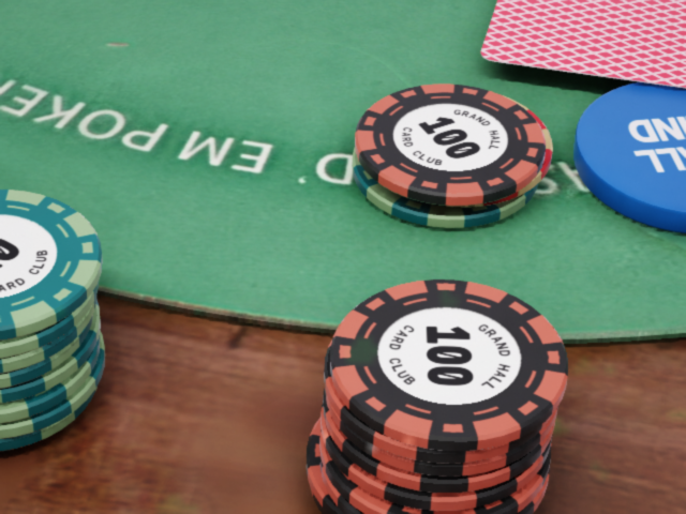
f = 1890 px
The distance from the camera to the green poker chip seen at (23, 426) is 335 millimetres.
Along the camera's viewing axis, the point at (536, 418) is 305 millimetres out.
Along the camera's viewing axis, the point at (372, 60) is 434 millimetres out.
